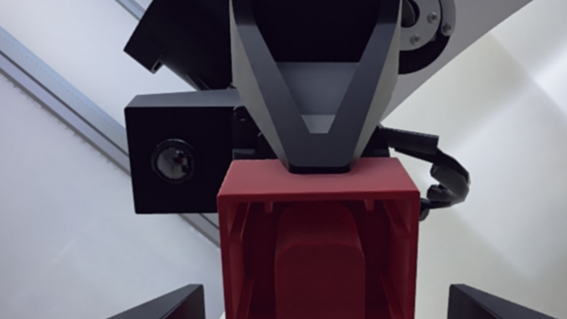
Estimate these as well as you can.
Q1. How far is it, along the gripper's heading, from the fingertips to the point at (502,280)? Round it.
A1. 29 centimeters

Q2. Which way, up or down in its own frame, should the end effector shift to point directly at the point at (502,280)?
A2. Down

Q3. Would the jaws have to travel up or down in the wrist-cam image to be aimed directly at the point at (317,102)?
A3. Up

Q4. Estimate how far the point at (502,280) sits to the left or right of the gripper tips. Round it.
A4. Right by 15 centimeters

